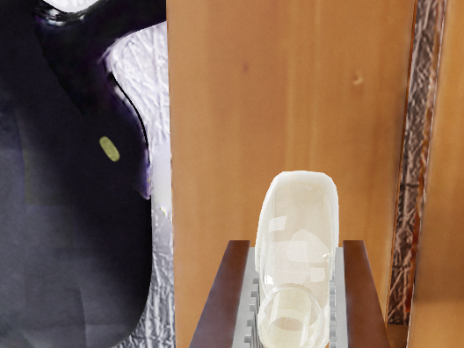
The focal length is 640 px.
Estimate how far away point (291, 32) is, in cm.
18.3
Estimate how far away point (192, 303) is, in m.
0.216
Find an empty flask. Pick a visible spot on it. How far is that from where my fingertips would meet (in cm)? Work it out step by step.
Where the fingertips would meet: at (296, 291), depth ≈ 14.4 cm
Empty flask: at (291, 271), depth ≈ 13.1 cm
Ahead = object depth − fingertip depth = 13.1 − 14.4 = -1.3 cm
Right of the fingertips ≈ -0.1 cm
Down from the fingertips ≈ -0.7 cm
Total distance = √(ahead² + right² + down²) = √((-1.3)² + (-0.1)² + (-0.7)²) = 1.5 cm
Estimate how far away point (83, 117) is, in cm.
24.3
